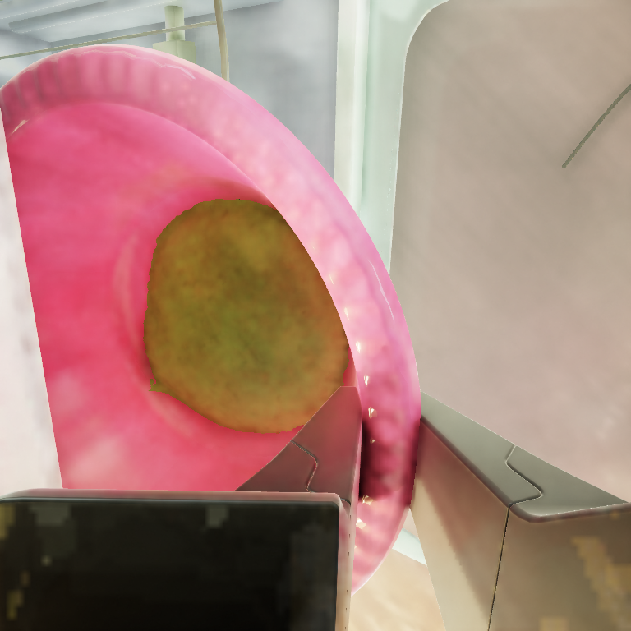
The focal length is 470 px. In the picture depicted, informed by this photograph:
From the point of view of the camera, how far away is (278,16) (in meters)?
0.221

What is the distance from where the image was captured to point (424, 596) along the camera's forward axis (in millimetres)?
299

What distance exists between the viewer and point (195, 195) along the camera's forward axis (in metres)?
0.145

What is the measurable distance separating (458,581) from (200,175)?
0.115m

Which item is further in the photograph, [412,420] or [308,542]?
[412,420]

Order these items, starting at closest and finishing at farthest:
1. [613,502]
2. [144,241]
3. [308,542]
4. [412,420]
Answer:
[308,542]
[613,502]
[412,420]
[144,241]

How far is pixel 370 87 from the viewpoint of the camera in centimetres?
20.6

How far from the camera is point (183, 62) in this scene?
0.281 ft

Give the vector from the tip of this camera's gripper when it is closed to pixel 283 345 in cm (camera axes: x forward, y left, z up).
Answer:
(3.0, 2.2, 1.3)

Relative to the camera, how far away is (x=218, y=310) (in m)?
0.145

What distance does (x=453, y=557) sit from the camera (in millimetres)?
72

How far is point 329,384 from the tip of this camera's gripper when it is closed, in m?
0.034

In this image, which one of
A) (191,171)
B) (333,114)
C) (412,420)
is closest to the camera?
(412,420)

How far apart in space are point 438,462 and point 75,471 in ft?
0.422

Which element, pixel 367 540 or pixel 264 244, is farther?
pixel 264 244

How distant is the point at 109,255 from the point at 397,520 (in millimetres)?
125

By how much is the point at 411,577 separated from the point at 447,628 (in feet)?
0.840

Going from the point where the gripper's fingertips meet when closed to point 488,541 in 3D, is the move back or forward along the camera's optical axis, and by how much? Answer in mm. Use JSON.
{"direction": "back", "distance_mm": 47}

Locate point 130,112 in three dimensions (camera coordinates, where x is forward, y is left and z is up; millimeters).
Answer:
(97, 38, 42)

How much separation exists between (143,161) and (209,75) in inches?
1.99

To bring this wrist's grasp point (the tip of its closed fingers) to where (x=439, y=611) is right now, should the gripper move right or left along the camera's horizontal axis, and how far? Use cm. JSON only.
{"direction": "right", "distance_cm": 6.5}

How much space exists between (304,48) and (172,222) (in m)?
0.122

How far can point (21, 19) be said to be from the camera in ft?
0.819

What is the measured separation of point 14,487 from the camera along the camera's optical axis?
0.099 m

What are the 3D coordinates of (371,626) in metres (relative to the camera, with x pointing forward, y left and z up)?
(0.326, -0.039, -0.215)

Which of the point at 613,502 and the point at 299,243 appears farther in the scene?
the point at 299,243

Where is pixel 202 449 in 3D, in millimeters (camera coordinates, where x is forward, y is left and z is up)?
(169, 40, -48)
